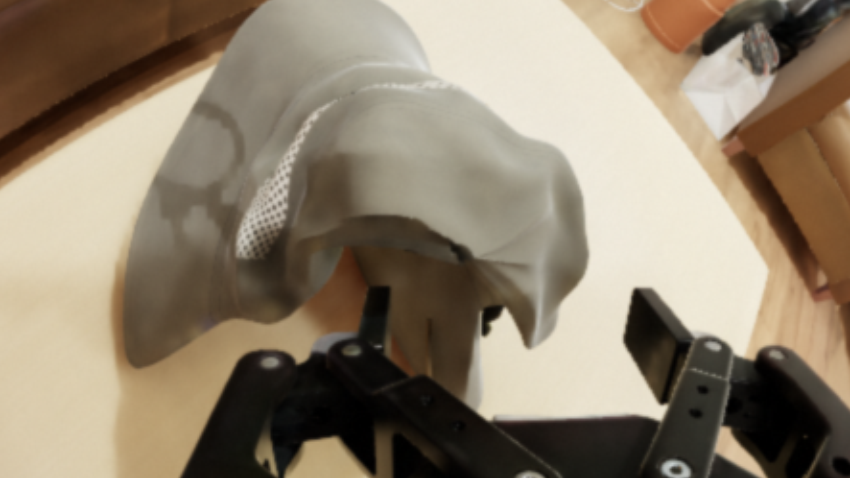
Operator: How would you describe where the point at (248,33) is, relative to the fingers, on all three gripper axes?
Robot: left by 116mm, up by 96mm and forward by 93mm
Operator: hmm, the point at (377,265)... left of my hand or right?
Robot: left
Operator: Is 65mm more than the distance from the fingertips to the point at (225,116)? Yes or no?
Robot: no
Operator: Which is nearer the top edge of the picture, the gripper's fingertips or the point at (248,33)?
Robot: the point at (248,33)
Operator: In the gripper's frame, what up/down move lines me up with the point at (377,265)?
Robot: down by 33mm
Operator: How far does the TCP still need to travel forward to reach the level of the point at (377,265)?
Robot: ~112mm
